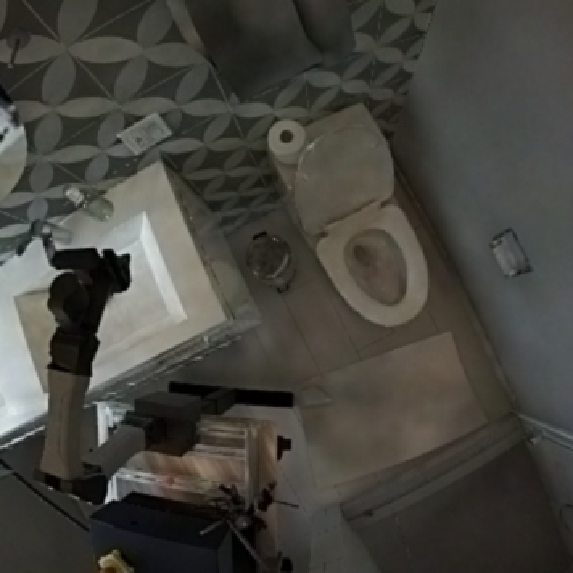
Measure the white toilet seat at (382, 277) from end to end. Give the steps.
Actual span ≈ 45.5 cm
Opposite edges: (350, 212), (405, 323)
Span in the image = √((405 - 350)² + (323 - 212)²) = 124 px
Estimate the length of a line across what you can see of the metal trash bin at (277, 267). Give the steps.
Actual span ≈ 18.2 cm
Opposite edges: (260, 278), (285, 241)
Span in the image = √((285 - 260)² + (278 - 241)²) = 45 px
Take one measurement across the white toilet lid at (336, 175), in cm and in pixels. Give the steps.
Actual span ≈ 35.5 cm
Opposite edges: (293, 197), (389, 150)
Span in the image = √((389 - 293)² + (197 - 150)²) = 107 px
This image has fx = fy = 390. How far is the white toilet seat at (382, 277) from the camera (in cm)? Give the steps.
Depth = focal length × actual span / span in the image = 390 × 45.5 / 124 = 143.1 cm
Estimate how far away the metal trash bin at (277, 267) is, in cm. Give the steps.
Depth = focal length × actual span / span in the image = 390 × 18.2 / 45 = 157.7 cm
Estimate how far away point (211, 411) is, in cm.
133.1
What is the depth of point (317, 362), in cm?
179.9
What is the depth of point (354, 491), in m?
1.71
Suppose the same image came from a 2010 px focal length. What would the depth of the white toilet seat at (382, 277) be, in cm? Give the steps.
Depth = focal length × actual span / span in the image = 2010 × 45.5 / 124 = 737.5 cm
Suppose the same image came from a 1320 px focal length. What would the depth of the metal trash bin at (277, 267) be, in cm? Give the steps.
Depth = focal length × actual span / span in the image = 1320 × 18.2 / 45 = 533.9 cm
